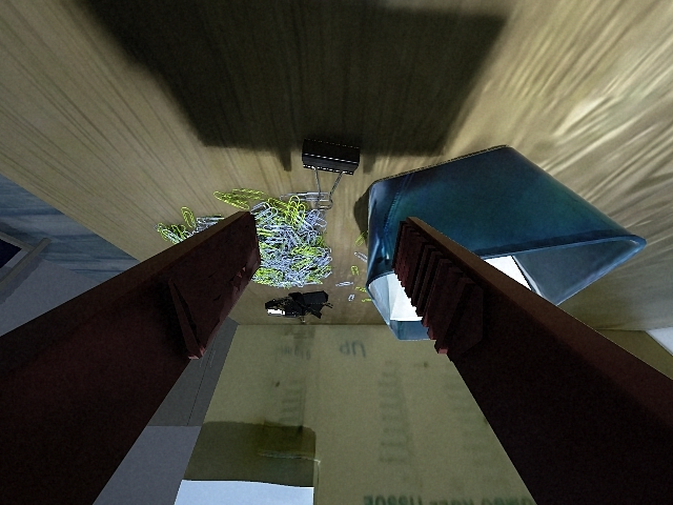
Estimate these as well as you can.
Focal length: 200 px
pixel (x=379, y=484) range from camera: 366 mm
the binder clip seen at (x=338, y=153) range from camera: 141 mm
pixel (x=466, y=335) range from camera: 40 mm
pixel (x=411, y=190) range from camera: 145 mm
pixel (x=437, y=165) range from camera: 153 mm
pixel (x=594, y=218) range from camera: 91 mm
viewer distance to pixel (x=529, y=211): 103 mm
pixel (x=558, y=309) depth: 30 mm
